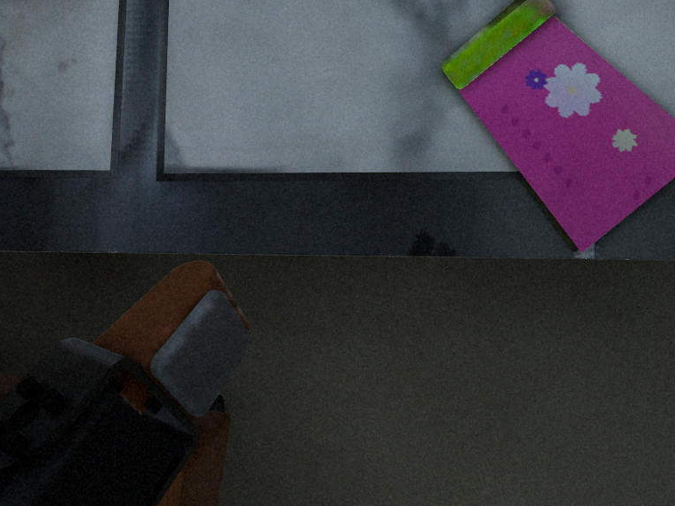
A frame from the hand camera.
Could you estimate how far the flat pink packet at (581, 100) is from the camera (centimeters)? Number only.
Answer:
38.1
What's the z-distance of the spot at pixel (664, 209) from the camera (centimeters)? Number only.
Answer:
38.1
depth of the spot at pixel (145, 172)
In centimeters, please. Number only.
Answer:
41.4
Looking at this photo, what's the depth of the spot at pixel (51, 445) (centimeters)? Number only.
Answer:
8.2
